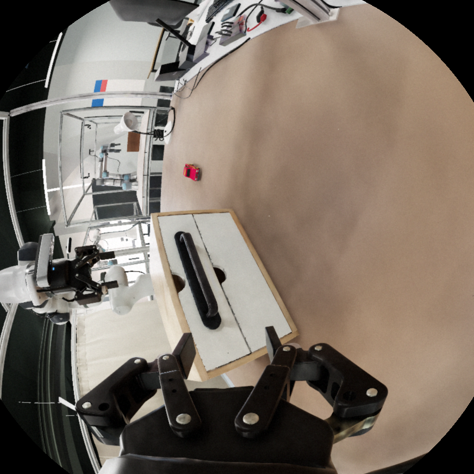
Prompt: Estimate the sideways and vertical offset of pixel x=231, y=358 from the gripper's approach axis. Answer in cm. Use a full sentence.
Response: The alignment correction needed for pixel x=231, y=358 in the gripper's frame is 0.2 cm to the left and 10.2 cm down.

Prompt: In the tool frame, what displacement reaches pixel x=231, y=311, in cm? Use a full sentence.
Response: In the gripper frame, the offset from the fingertips to pixel x=231, y=311 is 0.4 cm to the left, 3.9 cm down and 17.0 cm forward.

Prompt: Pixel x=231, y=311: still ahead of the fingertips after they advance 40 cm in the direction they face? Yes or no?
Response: No

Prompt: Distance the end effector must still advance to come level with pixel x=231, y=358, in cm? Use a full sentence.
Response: The along-axis distance from the fingertips to pixel x=231, y=358 works out to 11.7 cm.

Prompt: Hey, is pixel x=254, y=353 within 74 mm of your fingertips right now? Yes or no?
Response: No

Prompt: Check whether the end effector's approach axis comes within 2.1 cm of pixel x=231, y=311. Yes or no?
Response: No

